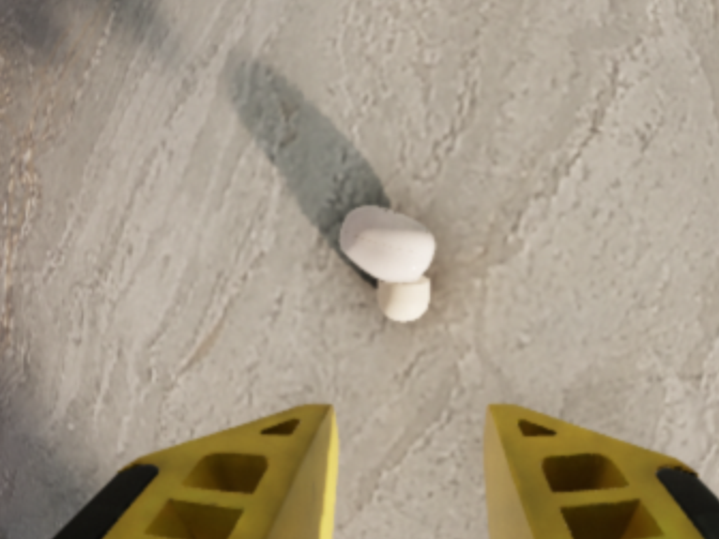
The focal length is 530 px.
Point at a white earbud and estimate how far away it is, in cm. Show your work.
Position in the image: (409, 242)
Edges: (364, 207), (427, 303)
Size in pixels = √((427 − 364)² + (303 − 207)²) = 115 px
Real size ≈ 2.5 cm
Depth = focal length × real size / size in pixels = 530 × 2.5 / 115 = 11.5 cm
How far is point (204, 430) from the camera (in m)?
0.131
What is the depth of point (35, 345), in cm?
13.2
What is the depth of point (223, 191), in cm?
12.7
